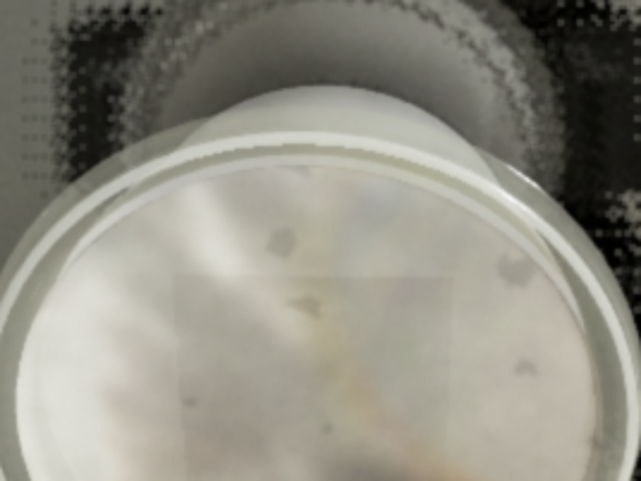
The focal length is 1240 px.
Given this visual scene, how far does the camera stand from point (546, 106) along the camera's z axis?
156mm

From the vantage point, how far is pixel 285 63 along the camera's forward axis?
0.156 m

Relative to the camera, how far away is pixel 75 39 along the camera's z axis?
0.156m

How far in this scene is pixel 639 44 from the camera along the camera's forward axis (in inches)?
5.98

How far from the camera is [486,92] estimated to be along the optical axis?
0.156 m

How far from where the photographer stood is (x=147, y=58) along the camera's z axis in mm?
156

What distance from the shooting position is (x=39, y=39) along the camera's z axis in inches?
6.15

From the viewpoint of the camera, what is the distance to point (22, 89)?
0.522 feet

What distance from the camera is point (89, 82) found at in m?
0.158
